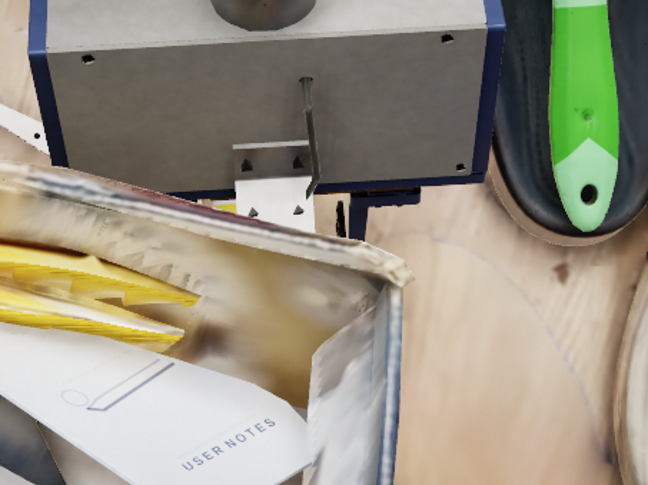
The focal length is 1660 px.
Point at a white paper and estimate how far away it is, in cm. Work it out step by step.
Location: (173, 452)
Endpoints: (55, 431), (160, 279)
Span in the image = sqrt((160 - 55)**2 + (431 - 279)**2) = 185 px
Actual span ~ 6.3 cm
Depth = focal length * actual span / span in the image = 1660 * 6.3 / 185 = 56.5 cm
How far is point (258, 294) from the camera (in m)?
0.55
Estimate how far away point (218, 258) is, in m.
0.53
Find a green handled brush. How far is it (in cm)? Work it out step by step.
Location: (591, 153)
Endpoints: (549, 103), (617, 103)
Span in the image = 617 - 549 = 68 px
Actual span ~ 2.8 cm
Depth = focal length * actual span / span in the image = 1660 * 2.8 / 68 = 68.4 cm
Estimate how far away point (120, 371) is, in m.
0.58
